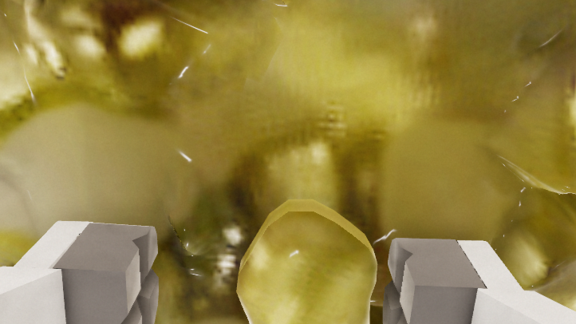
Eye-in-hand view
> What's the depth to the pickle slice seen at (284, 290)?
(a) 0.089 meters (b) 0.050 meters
a
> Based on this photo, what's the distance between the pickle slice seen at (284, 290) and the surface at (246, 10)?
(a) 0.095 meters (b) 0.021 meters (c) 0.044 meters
c
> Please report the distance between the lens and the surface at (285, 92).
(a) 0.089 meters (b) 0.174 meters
a
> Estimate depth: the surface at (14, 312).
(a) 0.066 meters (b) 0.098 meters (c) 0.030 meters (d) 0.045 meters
a
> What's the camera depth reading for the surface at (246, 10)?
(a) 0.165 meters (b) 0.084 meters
b
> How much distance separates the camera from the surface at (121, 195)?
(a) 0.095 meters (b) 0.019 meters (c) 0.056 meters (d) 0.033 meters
a
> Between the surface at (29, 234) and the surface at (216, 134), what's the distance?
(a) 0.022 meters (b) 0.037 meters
b
